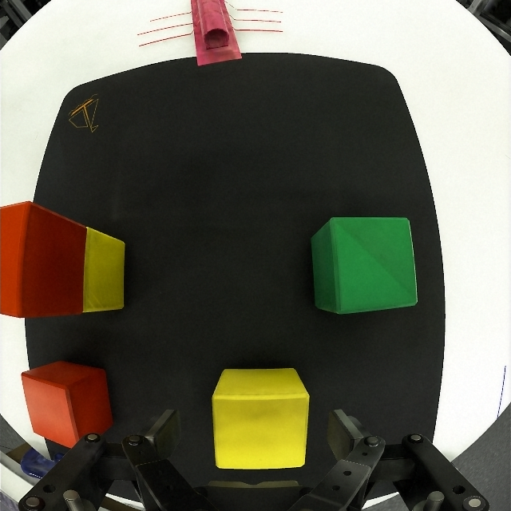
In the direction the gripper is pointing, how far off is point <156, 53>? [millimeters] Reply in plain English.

Around 25 mm to go.

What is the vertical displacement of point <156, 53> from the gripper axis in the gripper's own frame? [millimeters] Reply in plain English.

It's 329 mm up.

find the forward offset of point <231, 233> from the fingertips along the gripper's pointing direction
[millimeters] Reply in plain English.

About 25 mm, forward only.

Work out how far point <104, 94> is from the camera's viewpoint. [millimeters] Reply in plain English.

200 mm.

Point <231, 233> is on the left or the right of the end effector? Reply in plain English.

From what I can see, left.

